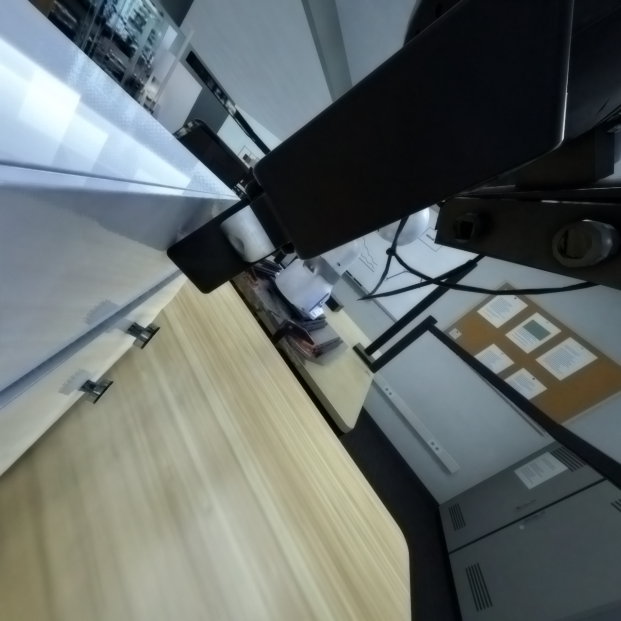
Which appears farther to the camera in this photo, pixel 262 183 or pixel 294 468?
pixel 294 468

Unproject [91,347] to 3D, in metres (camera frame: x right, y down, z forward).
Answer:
(-0.075, 0.012, 0.070)

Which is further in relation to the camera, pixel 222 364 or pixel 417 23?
pixel 222 364

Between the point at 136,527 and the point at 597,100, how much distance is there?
0.274 metres

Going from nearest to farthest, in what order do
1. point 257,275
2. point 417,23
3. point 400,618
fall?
point 417,23, point 400,618, point 257,275

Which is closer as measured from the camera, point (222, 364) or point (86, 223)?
point (86, 223)

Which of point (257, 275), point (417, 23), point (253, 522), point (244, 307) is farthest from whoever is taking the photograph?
point (257, 275)

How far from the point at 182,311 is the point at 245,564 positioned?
244mm

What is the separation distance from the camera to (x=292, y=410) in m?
0.282

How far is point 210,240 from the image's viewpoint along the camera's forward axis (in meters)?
0.077

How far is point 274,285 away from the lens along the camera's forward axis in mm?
570

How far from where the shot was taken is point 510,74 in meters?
0.033

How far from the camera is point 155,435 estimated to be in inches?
5.96

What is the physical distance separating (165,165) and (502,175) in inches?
5.02

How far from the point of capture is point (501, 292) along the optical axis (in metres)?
0.145

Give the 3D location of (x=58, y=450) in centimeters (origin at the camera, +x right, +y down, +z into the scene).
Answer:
(-14.1, 7.8, 11.5)

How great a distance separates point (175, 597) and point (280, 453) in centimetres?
11.6

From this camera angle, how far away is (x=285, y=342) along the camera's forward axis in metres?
0.461

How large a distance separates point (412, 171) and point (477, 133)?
0.011 meters

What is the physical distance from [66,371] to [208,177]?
4.15 inches

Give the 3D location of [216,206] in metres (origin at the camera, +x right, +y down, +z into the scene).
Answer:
(-0.044, -0.049, 0.097)

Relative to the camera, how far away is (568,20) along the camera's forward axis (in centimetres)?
3.0

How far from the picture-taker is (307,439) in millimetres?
262
